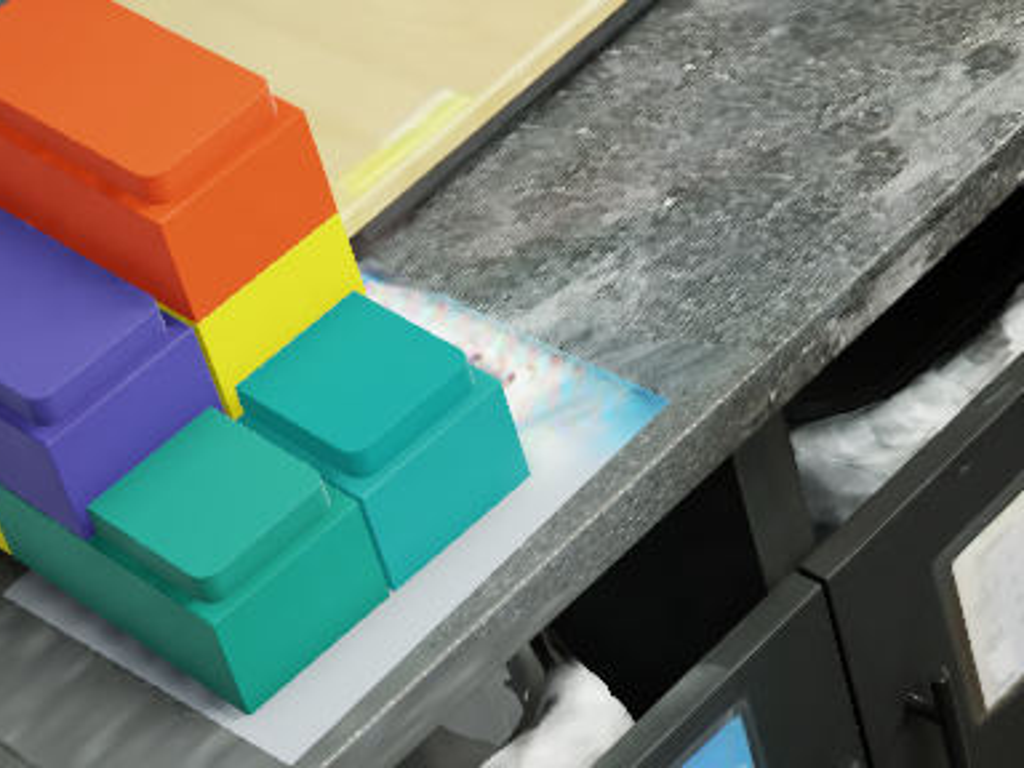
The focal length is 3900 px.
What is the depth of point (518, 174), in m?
2.08
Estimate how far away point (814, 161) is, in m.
2.03
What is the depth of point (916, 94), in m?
2.05
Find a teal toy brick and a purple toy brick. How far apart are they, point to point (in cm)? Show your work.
Teal toy brick: pixel (444, 468), depth ≈ 186.5 cm
Purple toy brick: pixel (38, 350), depth ≈ 184.1 cm
Difference in the image plane ≈ 20.0 cm
Depth difference = 186.5 − 184.1 = 2.4 cm
Distance = √(difference in the image plane² + depth difference²) = √(20.0² + 2.4²) = 20.1 cm
